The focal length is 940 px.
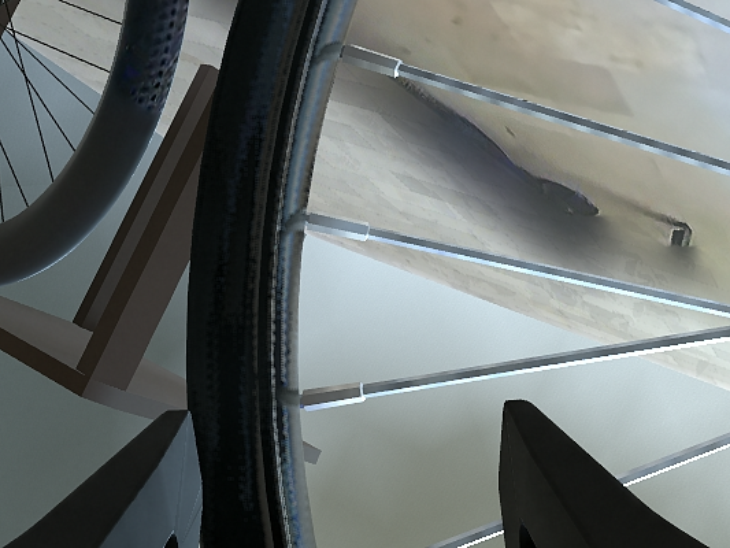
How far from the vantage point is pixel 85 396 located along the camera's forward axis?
1.386 meters

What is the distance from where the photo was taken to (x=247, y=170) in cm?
15.6

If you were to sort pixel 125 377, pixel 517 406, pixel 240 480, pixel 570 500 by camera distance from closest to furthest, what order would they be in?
1. pixel 570 500
2. pixel 517 406
3. pixel 240 480
4. pixel 125 377

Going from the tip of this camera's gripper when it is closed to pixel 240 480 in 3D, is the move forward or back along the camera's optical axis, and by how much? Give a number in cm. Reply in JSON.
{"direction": "forward", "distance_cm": 3.5}

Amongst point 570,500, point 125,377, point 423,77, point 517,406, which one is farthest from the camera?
point 125,377

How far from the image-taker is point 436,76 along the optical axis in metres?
0.175

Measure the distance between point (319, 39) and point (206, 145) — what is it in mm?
28

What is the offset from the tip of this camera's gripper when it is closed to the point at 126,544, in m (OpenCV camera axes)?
(-0.019, 0.003, -0.031)

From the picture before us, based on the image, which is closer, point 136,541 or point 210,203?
point 136,541

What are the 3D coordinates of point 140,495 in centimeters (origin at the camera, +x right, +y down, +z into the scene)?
(-2.1, 2.1, 8.8)

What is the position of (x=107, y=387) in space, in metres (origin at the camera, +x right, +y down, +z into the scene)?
(-0.383, 0.168, 1.404)

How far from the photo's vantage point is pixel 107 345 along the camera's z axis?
54.81 inches

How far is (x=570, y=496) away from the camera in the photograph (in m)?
0.082

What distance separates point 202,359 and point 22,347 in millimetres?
1416

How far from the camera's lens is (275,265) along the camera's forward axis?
0.158 meters

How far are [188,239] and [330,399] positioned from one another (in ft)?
4.253

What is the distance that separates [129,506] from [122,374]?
54.32 inches

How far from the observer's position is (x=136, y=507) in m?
0.087

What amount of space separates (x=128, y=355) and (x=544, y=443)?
1375 mm

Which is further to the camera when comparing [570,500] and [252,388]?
[252,388]

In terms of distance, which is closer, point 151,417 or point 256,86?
point 256,86

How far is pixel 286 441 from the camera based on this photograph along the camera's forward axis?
0.158 meters

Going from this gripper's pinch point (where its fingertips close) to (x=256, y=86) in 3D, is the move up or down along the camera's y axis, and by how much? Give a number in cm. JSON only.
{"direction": "up", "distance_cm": 5.2}

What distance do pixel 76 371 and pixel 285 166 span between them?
52.01 inches

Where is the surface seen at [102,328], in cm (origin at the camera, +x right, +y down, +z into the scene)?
(-39.5, 8.1, 141.5)

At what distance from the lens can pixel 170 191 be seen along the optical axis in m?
1.439

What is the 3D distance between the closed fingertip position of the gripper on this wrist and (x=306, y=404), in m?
0.058
